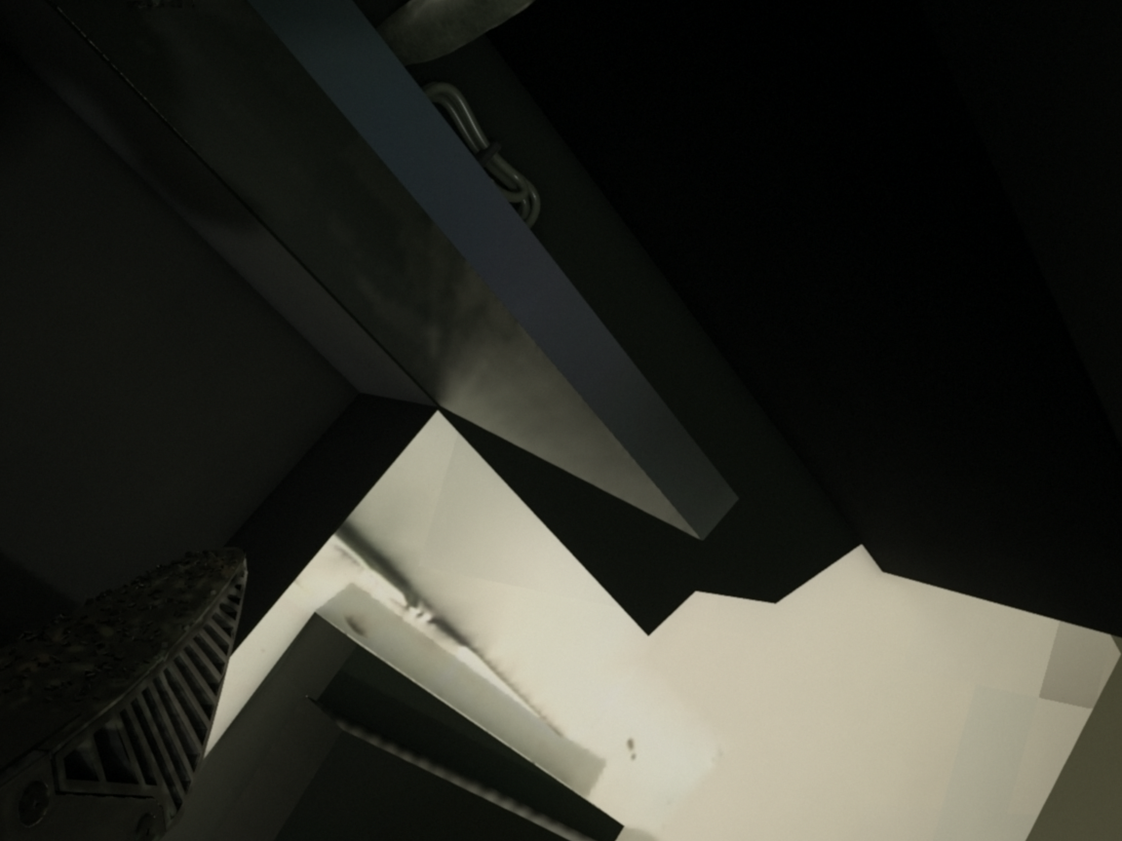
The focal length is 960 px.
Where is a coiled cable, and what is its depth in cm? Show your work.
Position in the image: (483, 158)
Edges: (434, 81), (538, 215)
Apparent size = √((538 - 434)² + (215 - 81)²) = 170 px
Physical size ≈ 10.8 cm
Depth = focal length · physical size / apparent size = 960 · 10.8 / 170 = 61.0 cm
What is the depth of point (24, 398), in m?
0.503
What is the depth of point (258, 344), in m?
0.569
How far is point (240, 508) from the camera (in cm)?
57.6
